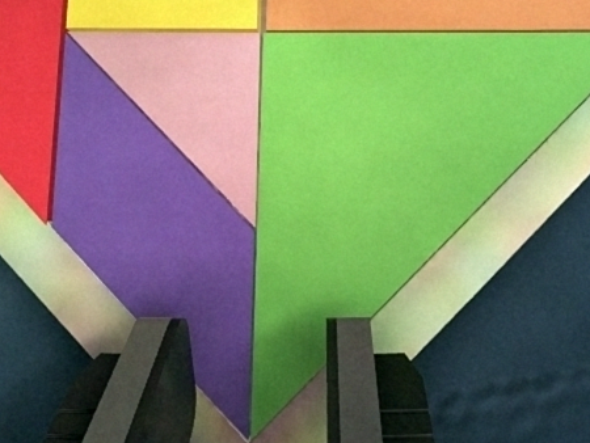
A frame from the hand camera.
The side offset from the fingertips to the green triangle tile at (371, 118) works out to two centimetres right.
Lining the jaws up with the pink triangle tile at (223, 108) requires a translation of one centimetre left and three centimetres up.
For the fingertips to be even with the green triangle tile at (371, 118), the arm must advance three centimetres.
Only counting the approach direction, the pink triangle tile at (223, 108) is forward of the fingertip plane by four centimetres.
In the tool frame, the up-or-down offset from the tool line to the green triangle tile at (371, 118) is three centimetres up.
